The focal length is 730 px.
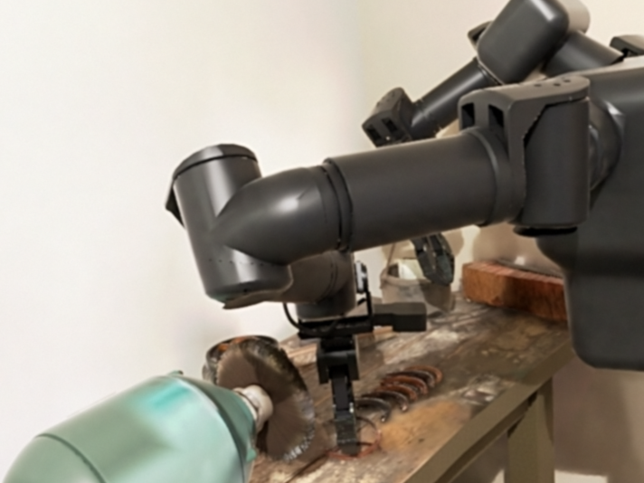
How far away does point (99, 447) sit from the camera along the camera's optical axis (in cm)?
71.7

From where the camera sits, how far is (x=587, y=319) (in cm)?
86.2

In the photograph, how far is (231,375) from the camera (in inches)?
37.70

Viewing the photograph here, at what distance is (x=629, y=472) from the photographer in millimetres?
1526

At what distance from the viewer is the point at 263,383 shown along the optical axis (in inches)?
36.28

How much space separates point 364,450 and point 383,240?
530mm

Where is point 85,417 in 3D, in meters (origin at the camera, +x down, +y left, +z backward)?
(0.179, 0.238, -0.760)

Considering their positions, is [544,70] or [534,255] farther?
[534,255]

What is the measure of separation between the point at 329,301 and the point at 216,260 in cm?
26.1

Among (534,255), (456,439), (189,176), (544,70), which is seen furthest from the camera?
(534,255)

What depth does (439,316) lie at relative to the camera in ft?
5.015

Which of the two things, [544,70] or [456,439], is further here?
[456,439]

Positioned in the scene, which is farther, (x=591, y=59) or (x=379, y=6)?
(x=379, y=6)

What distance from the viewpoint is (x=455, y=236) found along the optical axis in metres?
1.682

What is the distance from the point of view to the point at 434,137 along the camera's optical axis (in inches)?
54.85

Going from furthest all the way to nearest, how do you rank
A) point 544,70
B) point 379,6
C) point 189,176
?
point 379,6 > point 544,70 > point 189,176

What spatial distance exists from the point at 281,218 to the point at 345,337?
416mm

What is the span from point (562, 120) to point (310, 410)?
45.7 centimetres

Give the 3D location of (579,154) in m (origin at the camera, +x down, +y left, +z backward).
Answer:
(-0.081, -0.237, -0.663)

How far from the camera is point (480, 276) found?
1.534m

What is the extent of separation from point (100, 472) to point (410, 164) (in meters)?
0.406

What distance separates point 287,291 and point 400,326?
0.261m

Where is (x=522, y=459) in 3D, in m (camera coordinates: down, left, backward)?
(0.434, -0.398, -1.411)
